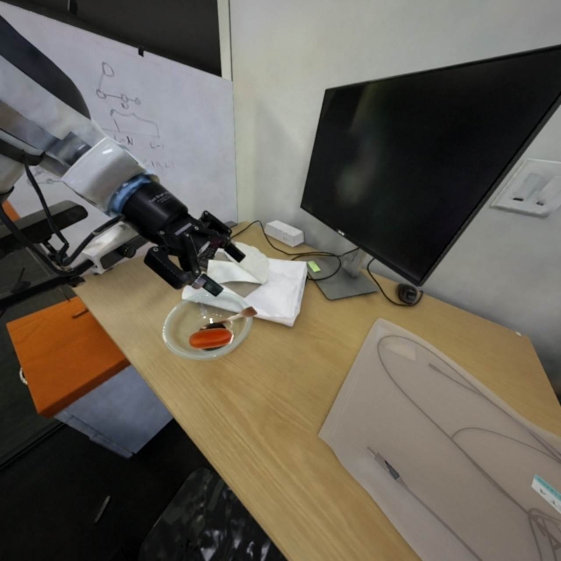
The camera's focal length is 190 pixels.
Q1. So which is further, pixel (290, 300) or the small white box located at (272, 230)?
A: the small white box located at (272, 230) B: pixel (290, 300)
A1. A

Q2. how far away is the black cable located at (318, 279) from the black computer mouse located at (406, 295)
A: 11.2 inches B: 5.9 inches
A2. A

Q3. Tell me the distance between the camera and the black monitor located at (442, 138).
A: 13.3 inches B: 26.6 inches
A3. A

